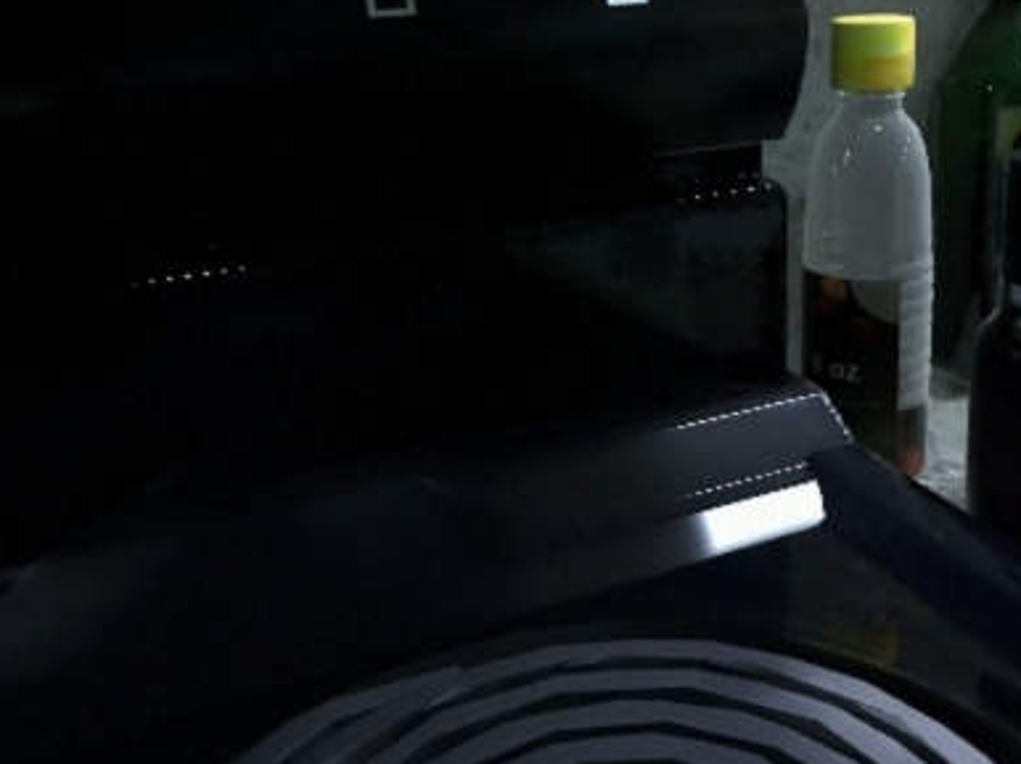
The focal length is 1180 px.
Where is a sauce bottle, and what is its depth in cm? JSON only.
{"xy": [876, 223], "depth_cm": 47.5}
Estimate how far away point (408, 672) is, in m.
0.307
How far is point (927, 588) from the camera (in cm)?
34.3
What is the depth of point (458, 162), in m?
0.375
